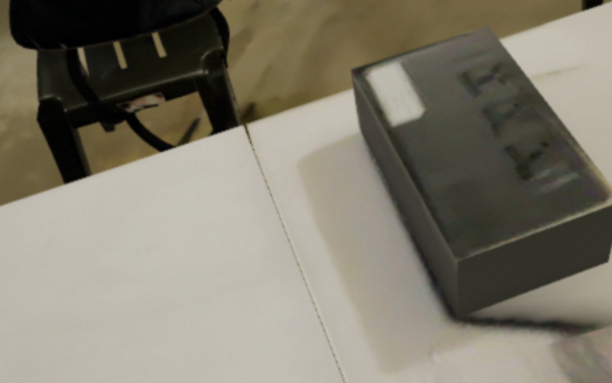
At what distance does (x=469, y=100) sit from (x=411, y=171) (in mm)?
104

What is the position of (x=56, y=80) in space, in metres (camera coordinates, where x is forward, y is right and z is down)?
(1.562, -0.485, -0.217)

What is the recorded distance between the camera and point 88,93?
150.9cm

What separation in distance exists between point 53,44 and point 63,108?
0.143 m

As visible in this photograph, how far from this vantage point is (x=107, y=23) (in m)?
1.550

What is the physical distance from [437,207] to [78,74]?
3.403 ft

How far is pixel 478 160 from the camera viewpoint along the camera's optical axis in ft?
2.412

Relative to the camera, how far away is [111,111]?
152.3 cm

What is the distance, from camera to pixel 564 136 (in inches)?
29.10

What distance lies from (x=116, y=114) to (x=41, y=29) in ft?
0.725

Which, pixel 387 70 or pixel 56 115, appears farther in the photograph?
pixel 56 115

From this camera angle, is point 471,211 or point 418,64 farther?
point 418,64

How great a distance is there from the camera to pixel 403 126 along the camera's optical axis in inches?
30.54

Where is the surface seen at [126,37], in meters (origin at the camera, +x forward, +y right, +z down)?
(1.568, -0.350, -0.300)

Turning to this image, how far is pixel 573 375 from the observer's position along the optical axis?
0.680m

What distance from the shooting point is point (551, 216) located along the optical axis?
68.5 cm

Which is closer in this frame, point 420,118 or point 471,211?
point 471,211

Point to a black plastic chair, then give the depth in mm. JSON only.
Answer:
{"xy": [138, 81], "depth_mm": 1523}
